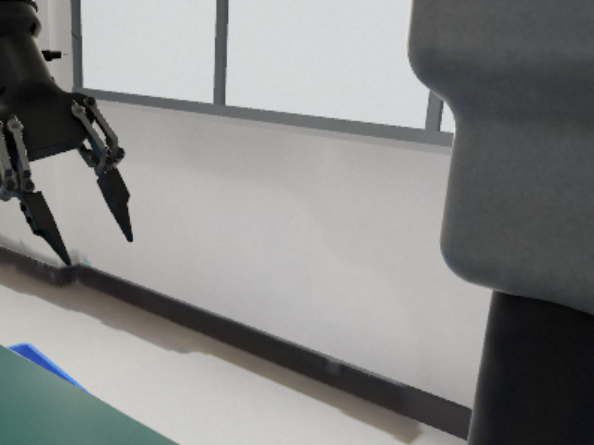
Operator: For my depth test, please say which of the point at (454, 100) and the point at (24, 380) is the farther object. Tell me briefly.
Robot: The point at (24, 380) is further.
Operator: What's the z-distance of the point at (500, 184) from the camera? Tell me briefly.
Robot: The camera is 530 mm from the point at (500, 184).
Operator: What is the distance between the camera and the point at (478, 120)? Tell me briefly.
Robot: It's about 532 mm away.
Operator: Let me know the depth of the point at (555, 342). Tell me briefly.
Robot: Looks like 542 mm.
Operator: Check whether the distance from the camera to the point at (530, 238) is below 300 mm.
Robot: Nope
